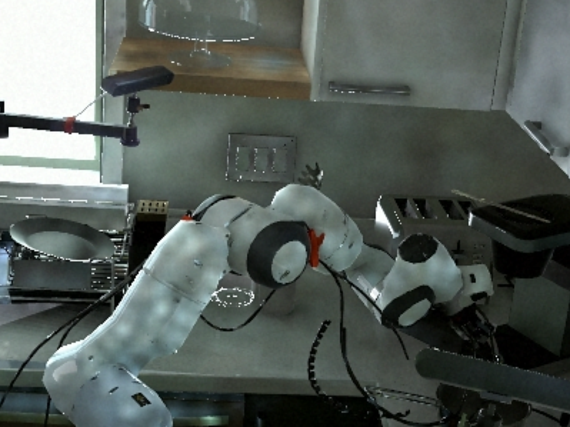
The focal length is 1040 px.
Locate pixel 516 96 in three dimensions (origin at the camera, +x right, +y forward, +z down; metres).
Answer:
(0.488, 2.174, -0.247)

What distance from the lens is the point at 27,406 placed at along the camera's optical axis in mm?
2074

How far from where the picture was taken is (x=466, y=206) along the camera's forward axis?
8.474 ft

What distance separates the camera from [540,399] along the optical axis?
1019 millimetres

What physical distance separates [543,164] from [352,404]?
895 millimetres

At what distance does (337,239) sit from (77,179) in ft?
3.65

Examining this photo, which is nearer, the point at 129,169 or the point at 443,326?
the point at 443,326

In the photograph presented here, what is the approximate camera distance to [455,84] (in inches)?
87.42

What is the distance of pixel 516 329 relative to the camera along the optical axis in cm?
228.0

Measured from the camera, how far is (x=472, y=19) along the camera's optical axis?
217.1 centimetres

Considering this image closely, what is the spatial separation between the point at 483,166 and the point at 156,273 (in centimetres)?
132.7

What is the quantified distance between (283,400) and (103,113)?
2.812 feet

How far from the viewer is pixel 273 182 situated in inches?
103.05

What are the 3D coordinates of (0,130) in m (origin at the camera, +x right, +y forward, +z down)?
(-0.551, 2.036, -0.161)

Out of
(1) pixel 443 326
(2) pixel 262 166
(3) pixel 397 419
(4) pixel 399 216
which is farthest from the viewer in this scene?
(2) pixel 262 166

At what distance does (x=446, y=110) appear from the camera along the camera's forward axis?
8.457 feet

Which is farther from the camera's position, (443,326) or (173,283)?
(443,326)
